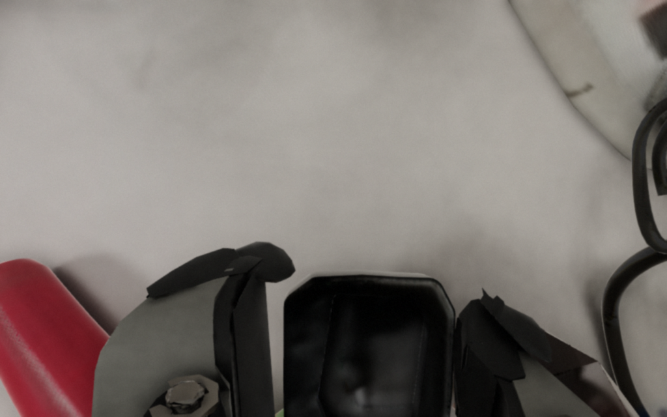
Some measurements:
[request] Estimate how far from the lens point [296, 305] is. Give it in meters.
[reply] 0.10
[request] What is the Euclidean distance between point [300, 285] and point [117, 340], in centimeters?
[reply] 5
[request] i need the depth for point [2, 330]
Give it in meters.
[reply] 0.12
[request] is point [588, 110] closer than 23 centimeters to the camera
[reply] yes
